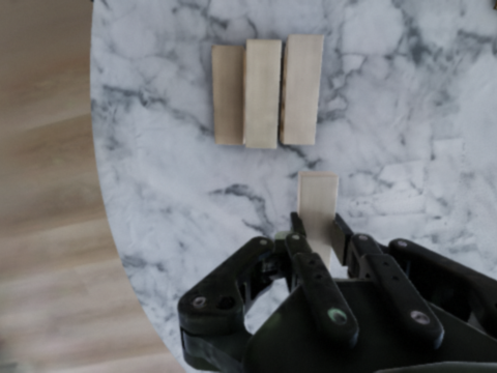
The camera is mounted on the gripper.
1. How much farther forward along the approach axis is the wooden block at (300, 93) than the fingertips? Give it in inches. Tell me briefly.
About 0.8 in along the axis.
2. What move in the plane perpendicular to the gripper's axis makes the tool tip face the wooden block at (300, 93) head-on? Give it in inches. Reply in plain English.
Needs 0.4 in to the left and 3.7 in up to point at the wooden block at (300, 93).
